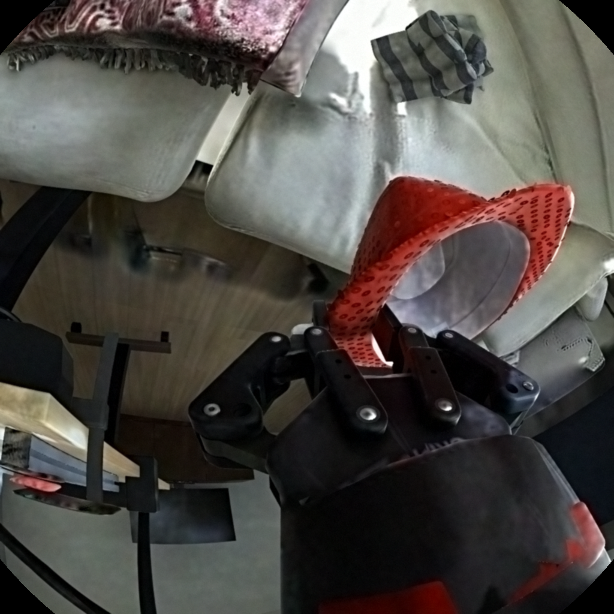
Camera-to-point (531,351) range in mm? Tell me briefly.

Somewhere near 1220 mm.

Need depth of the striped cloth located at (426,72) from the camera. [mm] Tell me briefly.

Depth: 233 mm.

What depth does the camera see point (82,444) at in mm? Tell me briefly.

196 mm, roughly.

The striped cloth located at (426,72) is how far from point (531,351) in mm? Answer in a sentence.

That's roughly 1632 mm.

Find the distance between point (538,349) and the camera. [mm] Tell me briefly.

1189 mm.

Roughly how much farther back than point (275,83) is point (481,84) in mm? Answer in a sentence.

The gap is 37 mm.

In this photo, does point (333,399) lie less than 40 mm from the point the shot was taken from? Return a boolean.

False

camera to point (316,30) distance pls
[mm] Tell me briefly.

Depth: 143 mm.

